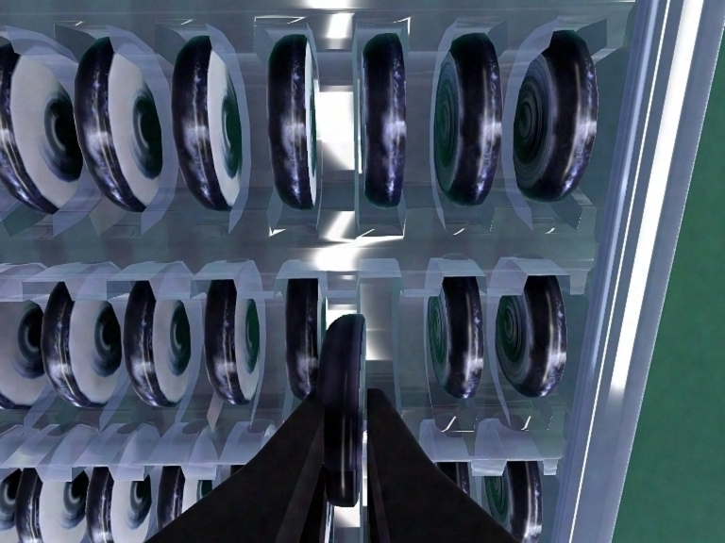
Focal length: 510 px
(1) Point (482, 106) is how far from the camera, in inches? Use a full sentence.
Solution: Relative to the camera, point (482, 106) sits at a depth of 4.1 in.
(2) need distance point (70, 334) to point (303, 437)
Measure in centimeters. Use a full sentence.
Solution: Point (70, 334) and point (303, 437) sit about 7.7 cm from each other.
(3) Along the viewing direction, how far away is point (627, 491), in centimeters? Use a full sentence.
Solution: Point (627, 491) is at a depth of 19.0 cm.
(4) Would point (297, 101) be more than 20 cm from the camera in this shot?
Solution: Nope
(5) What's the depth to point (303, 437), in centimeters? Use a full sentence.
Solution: Seen from the camera, point (303, 437) lies at a depth of 7.7 cm.
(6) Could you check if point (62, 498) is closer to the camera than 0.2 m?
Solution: Yep
